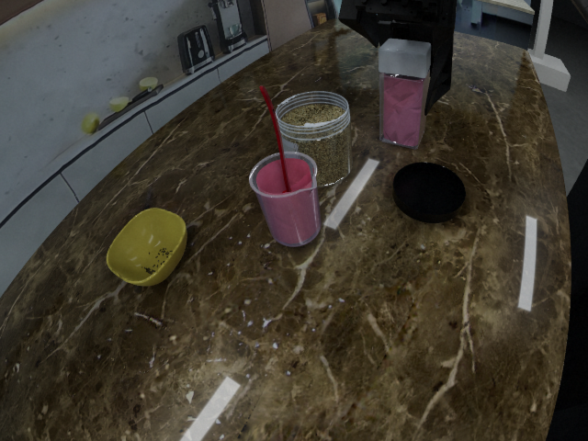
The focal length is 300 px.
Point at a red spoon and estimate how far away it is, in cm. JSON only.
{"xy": [266, 98], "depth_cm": 24.0}
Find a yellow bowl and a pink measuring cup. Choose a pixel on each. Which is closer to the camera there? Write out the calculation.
Yellow bowl: pixel (137, 243), depth ≈ 32.9 cm
Pink measuring cup: pixel (291, 209), depth ≈ 26.0 cm
Comparison: 26.0 < 32.9
Closer to the camera: pink measuring cup
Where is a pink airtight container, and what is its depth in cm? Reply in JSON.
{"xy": [398, 115], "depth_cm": 35.3}
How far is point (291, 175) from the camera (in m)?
0.303
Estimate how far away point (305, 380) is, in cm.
22.3
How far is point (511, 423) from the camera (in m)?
0.160
